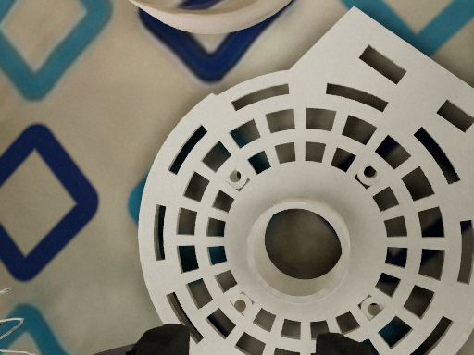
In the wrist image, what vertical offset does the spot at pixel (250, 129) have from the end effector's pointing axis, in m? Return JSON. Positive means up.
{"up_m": 0.05}
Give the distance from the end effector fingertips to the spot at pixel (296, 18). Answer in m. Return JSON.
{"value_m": 0.11}
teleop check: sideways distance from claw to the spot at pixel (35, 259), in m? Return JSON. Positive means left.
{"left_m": 0.08}
